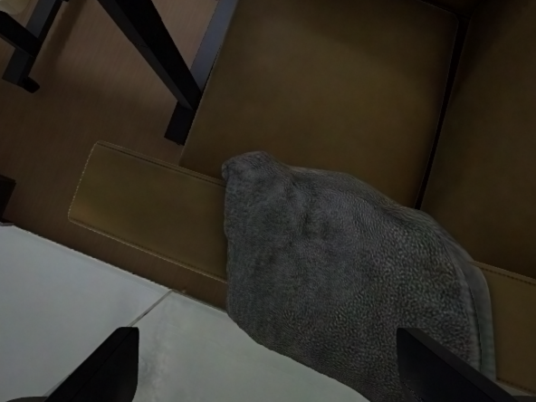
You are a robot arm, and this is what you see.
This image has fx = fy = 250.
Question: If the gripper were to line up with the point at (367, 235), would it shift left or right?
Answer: It's right for the point at (367, 235).

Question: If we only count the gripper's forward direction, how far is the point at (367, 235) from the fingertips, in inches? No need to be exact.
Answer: Something like 5 inches.

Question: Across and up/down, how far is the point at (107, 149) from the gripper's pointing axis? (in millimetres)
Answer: It's 170 millimetres to the left and 115 millimetres up in the gripper's frame.

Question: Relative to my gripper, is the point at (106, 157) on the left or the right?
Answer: Confirmed: left.

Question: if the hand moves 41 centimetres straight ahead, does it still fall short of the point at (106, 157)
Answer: No.

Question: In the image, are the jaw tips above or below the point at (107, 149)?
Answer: The jaw tips appear below the point at (107, 149) in the image.

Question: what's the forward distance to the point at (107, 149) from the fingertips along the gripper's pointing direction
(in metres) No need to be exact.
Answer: Looks like 0.18 metres.

